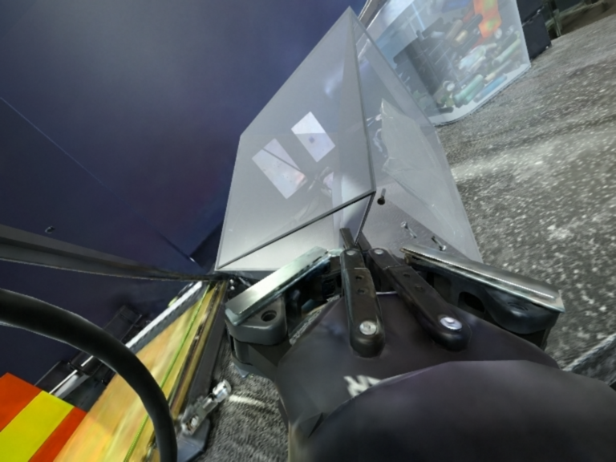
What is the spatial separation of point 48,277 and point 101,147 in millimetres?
409

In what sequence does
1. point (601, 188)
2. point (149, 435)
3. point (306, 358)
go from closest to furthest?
1. point (306, 358)
2. point (601, 188)
3. point (149, 435)

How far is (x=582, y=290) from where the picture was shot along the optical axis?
138 mm

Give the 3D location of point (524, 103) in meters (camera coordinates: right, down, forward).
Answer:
(0.304, -0.179, 0.329)

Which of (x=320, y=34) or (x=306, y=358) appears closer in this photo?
(x=306, y=358)

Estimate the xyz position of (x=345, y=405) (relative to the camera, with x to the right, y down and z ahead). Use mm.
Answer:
(7, 33, 44)

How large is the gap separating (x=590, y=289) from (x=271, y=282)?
0.185 metres

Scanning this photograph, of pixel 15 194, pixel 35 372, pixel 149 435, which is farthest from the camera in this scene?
pixel 35 372

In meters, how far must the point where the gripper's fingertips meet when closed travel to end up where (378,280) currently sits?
0.051

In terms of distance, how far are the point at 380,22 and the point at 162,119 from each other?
0.535 m

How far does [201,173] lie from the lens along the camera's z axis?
644mm

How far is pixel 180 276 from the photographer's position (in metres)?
0.390

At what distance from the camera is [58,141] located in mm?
574

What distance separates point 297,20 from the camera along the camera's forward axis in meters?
0.575

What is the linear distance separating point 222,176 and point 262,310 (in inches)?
24.98

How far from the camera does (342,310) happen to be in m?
0.091

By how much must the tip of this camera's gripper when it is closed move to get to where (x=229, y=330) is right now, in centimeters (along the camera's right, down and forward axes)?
(-6.0, 3.0, -8.6)

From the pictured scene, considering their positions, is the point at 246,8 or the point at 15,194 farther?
the point at 15,194

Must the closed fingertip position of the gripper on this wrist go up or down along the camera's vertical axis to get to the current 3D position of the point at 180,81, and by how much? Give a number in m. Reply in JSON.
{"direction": "up", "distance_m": 0.375}

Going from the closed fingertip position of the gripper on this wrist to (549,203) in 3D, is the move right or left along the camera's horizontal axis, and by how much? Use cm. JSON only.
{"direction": "right", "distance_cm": 16.9}

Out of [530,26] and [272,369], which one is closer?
[272,369]

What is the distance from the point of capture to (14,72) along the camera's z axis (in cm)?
52.4

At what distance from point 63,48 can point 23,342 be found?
2.723 feet

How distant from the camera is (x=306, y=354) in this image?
7.4cm

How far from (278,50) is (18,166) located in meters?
0.704

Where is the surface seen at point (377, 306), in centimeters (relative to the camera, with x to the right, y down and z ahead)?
(2.4, 2.7, 8.2)

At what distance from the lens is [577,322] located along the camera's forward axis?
0.426 feet
